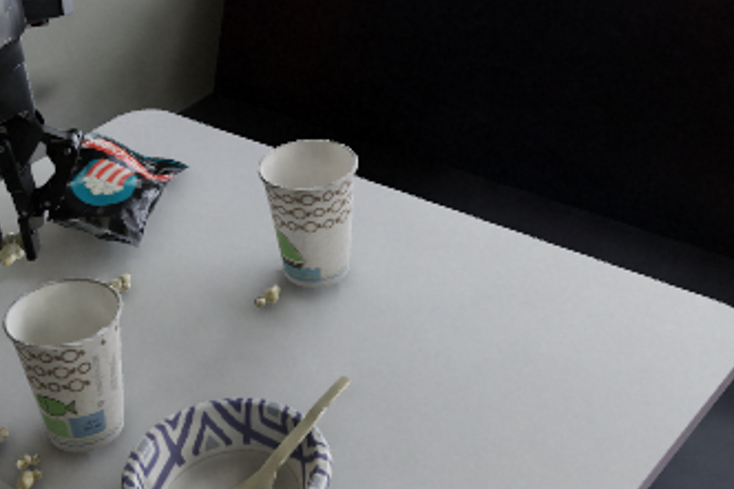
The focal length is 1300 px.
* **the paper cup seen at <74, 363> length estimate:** 13.3 centimetres.
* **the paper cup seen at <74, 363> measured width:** 7.4 centimetres.
